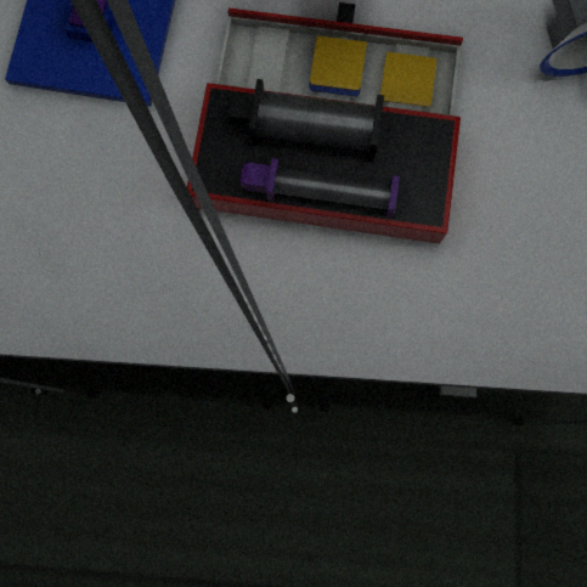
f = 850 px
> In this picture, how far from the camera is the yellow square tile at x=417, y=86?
~794 mm
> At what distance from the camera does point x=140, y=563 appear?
~1469 mm
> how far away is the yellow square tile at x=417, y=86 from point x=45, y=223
~375 mm
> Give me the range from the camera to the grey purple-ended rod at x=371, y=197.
~723 mm
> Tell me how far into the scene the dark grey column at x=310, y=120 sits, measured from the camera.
~717 mm
